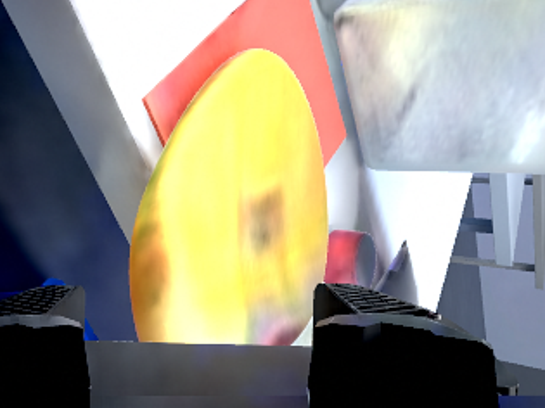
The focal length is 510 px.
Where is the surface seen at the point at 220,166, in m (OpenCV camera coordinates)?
(-0.026, -0.018, 0.244)

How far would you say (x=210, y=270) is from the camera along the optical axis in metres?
0.246

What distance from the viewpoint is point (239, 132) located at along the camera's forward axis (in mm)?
259

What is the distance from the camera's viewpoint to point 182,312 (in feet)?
0.723

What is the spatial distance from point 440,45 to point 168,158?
24.8cm

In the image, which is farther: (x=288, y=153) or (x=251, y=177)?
(x=288, y=153)

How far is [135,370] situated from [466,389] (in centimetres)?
6.3

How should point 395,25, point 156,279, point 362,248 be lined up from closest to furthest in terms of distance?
point 156,279
point 395,25
point 362,248

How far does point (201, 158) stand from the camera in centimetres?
22.8

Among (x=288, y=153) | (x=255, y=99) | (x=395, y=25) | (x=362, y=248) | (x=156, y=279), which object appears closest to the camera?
(x=156, y=279)

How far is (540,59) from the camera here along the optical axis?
367 millimetres

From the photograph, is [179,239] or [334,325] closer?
[334,325]

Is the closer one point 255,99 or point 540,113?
point 255,99

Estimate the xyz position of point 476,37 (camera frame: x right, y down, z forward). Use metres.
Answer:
(0.137, -0.116, 0.372)

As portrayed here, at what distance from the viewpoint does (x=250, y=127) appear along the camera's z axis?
26.9 cm

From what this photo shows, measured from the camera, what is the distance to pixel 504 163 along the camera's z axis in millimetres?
429

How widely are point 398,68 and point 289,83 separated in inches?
5.58

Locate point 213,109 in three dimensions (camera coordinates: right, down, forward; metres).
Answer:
(-0.029, -0.045, 0.238)

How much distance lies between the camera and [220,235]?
0.254m

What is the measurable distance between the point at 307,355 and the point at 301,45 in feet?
1.037

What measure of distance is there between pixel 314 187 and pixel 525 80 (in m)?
0.168

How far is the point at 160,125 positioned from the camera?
0.237m

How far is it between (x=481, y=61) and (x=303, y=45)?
124 mm
